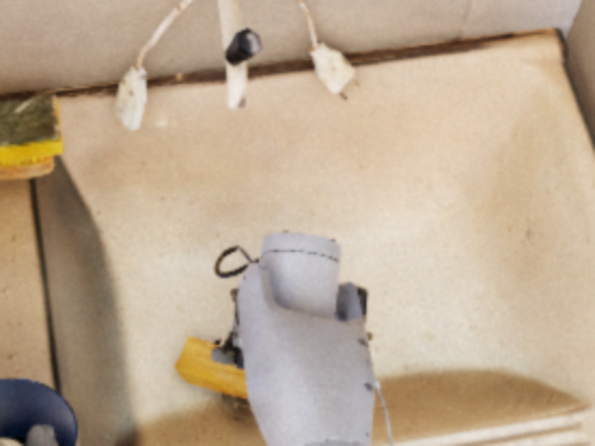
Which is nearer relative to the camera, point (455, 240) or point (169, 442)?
point (169, 442)

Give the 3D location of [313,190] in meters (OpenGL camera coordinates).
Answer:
(0.019, 0.038, -1.551)

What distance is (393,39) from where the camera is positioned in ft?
4.58

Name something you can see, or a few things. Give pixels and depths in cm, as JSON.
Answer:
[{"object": "off-white electrical plug", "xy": [130, 115], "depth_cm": 132.6}]

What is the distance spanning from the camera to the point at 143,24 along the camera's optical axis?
128.5 centimetres

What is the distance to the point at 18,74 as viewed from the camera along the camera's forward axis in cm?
131.4

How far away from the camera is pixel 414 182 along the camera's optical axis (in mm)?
1577

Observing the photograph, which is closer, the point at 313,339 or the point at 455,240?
the point at 313,339

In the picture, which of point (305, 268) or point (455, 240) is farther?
point (455, 240)

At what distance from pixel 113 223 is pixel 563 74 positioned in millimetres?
533

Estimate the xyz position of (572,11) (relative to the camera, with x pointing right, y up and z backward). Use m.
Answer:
(0.296, 0.228, -1.420)

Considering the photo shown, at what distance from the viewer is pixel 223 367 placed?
1498mm

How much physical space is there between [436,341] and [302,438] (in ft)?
1.68

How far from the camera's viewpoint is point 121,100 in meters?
1.33

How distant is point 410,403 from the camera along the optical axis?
5.001 feet

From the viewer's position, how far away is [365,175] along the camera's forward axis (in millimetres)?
1550

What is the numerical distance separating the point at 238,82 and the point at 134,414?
469 mm

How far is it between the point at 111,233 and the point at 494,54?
481 mm
